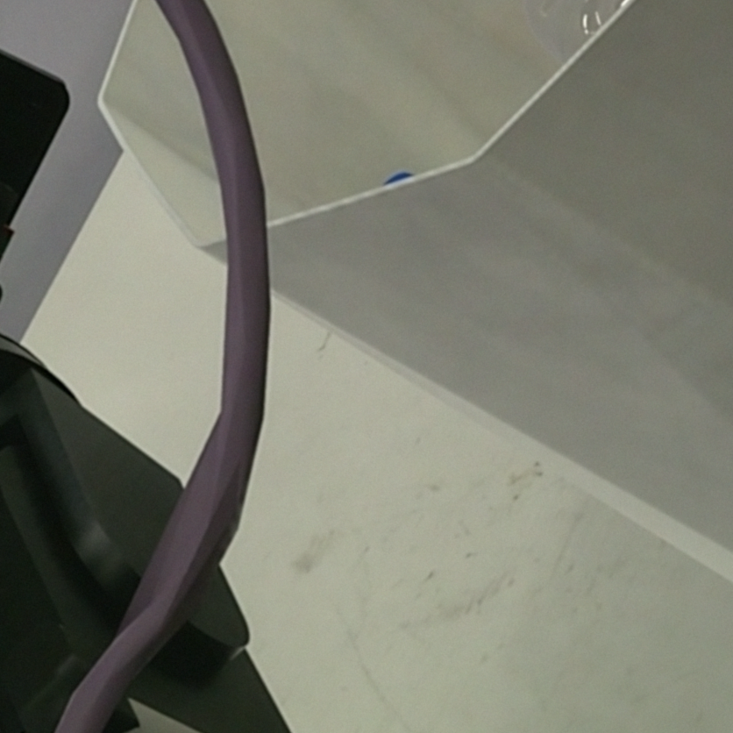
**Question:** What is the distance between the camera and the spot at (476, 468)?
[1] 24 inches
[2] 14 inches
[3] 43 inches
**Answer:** 3

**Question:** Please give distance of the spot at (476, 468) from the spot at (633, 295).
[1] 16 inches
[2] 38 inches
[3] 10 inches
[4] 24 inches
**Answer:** 1

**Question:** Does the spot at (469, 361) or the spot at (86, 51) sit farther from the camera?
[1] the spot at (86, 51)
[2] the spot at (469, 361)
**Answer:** 1

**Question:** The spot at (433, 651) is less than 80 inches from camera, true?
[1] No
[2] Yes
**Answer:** 2

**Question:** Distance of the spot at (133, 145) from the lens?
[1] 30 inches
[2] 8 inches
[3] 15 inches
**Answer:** 1

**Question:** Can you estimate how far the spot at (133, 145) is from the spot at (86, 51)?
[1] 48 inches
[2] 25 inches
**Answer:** 2

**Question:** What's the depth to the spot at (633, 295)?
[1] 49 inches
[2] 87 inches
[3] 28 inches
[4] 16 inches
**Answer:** 3

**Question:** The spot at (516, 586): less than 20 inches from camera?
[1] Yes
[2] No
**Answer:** 2

